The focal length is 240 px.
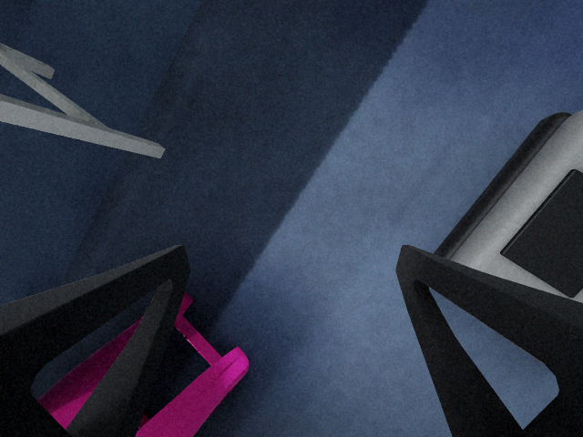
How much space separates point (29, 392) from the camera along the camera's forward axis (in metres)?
0.04

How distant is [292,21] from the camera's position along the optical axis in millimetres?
738

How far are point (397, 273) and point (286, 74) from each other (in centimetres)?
80.2

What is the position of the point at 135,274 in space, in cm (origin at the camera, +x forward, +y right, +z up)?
(7.0, -4.5, -1.6)

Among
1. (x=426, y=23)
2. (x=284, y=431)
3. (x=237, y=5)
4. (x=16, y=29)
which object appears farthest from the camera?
(x=16, y=29)

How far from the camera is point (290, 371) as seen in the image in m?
0.82

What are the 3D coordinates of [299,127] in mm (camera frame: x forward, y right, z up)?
(756, 24, 283)

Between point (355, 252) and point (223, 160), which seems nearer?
point (355, 252)

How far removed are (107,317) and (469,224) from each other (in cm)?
70.3

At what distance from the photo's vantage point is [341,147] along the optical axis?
735mm

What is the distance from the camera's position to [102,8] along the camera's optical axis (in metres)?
0.87

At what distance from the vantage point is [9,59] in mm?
716

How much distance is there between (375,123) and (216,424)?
1.17 m

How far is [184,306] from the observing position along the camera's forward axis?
836 millimetres

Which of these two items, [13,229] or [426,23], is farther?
[13,229]

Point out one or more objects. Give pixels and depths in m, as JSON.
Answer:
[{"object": "pink stool", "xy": [186, 421], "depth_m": 0.600}]

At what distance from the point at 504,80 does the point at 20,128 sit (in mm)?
1680

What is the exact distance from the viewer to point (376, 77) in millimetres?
702
